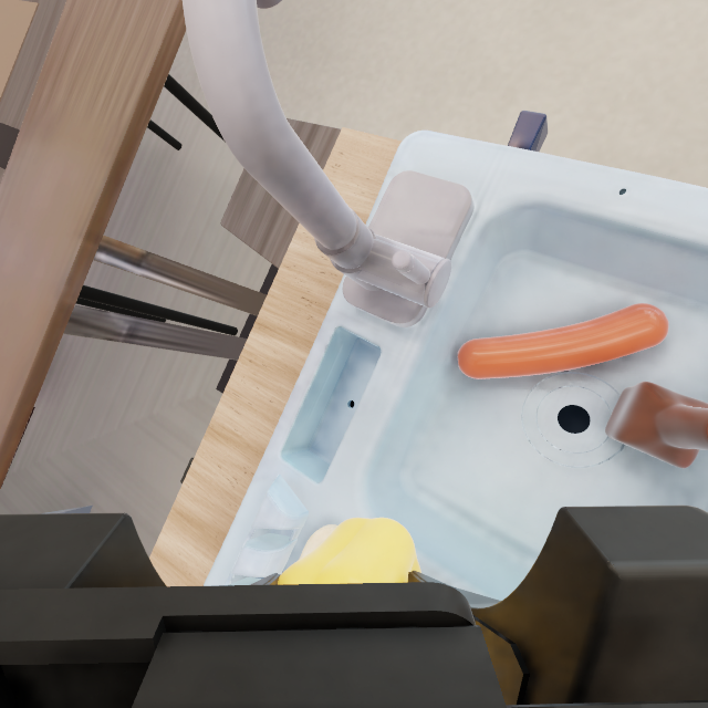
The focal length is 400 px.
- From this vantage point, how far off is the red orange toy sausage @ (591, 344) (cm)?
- The camera is 22.9 centimetres from the red orange toy sausage @ (591, 344).
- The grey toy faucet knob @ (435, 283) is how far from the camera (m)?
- The camera is 0.188 metres from the grey toy faucet knob @ (435, 283).
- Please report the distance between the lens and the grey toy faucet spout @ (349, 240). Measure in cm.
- Looks like 18.1 centimetres.
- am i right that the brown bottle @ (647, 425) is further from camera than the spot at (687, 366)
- No.
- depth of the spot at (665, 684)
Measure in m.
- Depth: 0.049 metres.
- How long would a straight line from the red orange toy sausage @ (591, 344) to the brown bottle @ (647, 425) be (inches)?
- Estimated: 2.2 inches.
